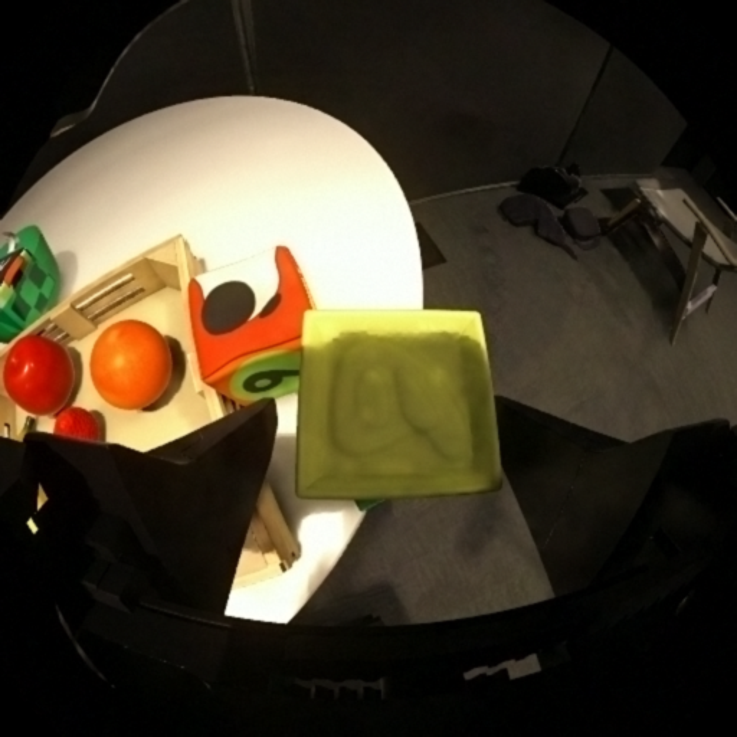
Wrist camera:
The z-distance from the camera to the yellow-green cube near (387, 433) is 8.7 centimetres.
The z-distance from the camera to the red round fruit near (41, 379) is 18.8 centimetres.
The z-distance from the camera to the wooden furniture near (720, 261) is 79.3 centimetres.
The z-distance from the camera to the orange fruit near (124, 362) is 18.6 centimetres.
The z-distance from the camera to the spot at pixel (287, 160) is 36.3 centimetres.
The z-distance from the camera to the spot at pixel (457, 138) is 107.0 centimetres.
